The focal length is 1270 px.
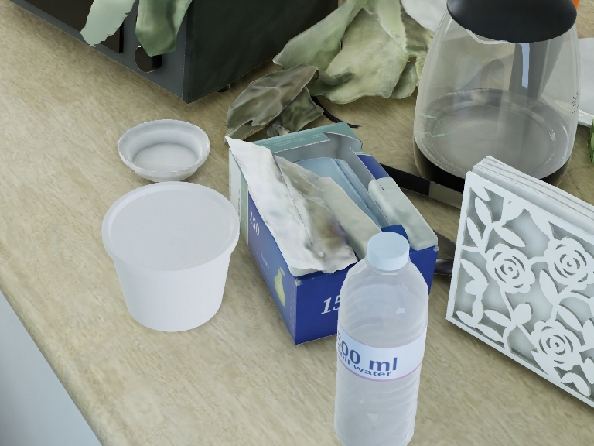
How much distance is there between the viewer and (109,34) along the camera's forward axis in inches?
47.66

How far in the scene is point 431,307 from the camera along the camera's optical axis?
110.8 centimetres

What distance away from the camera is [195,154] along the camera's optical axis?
126.3 cm

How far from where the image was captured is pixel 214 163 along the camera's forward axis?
1.255 m

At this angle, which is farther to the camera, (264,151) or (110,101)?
(110,101)

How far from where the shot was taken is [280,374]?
104.7cm

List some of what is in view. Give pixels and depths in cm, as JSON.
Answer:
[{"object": "crumpled white packaging", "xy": [295, 176], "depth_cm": 107.4}, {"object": "water bottle", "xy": [386, 321], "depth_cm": 87.6}, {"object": "white plastic container", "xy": [163, 261], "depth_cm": 102.5}, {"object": "white patterned napkin holder", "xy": [510, 283], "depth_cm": 101.3}, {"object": "small white round container", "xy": [143, 144], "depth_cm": 126.8}]

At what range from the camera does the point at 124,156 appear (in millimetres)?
1235

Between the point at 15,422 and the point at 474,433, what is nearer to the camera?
the point at 474,433

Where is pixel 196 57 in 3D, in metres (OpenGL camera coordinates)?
(-0.101, 0.166, -1.270)

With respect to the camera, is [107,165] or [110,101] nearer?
[107,165]

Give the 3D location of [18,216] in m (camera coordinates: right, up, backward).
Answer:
(-0.263, 0.006, -1.192)

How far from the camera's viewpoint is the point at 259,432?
1000mm

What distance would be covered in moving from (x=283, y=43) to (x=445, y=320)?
0.418 metres

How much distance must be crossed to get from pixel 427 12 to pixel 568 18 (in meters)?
0.255

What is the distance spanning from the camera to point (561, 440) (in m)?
0.998

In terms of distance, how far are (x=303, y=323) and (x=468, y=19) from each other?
0.994 ft

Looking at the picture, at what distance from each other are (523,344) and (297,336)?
187mm
